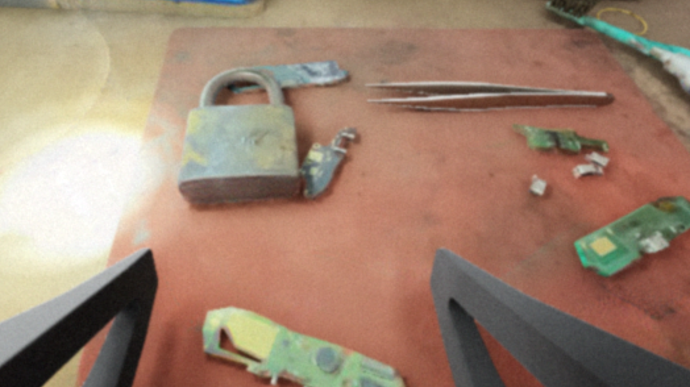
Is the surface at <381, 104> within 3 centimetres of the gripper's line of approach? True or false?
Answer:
false
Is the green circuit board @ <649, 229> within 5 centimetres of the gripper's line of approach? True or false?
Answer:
false
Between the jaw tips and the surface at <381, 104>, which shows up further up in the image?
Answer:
the surface at <381, 104>
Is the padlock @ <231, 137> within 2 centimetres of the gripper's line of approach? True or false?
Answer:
false
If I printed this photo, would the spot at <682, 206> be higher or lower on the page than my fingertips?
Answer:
higher
